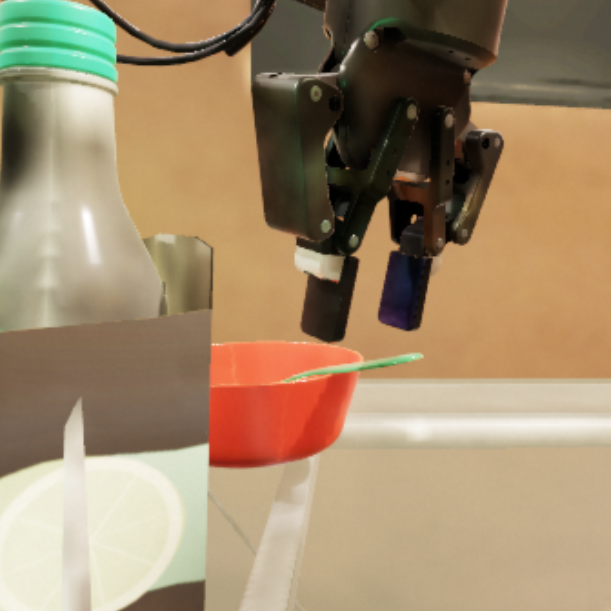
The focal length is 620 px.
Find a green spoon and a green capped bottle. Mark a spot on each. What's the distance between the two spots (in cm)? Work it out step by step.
Green spoon: pixel (346, 366), depth ~ 30.0 cm
Green capped bottle: pixel (66, 268), depth ~ 13.3 cm
Offset in the image plane ~ 6.8 cm
Depth offset = 30.0 - 13.3 = 16.7 cm
Distance = sqrt(offset in the image plane**2 + depth offset**2) = sqrt(6.8**2 + 16.7**2) = 18.0 cm
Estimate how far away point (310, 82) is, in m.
0.215
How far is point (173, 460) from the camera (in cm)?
14.2
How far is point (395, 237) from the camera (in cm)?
30.5
